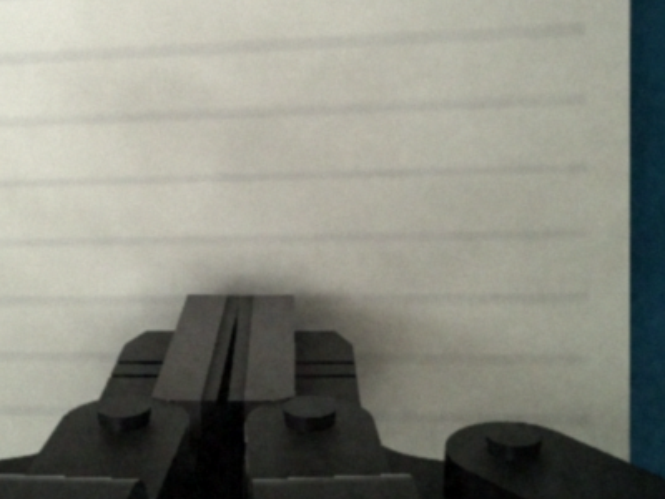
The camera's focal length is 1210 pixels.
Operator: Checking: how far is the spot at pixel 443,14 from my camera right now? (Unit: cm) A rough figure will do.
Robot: 14 centimeters
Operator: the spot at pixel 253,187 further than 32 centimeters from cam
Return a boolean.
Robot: false
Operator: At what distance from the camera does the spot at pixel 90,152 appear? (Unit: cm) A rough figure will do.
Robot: 16 centimeters
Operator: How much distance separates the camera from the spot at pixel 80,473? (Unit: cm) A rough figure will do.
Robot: 10 centimeters
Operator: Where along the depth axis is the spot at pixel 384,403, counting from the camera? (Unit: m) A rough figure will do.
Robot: 0.16 meters
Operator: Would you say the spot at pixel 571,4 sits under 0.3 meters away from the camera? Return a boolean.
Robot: true
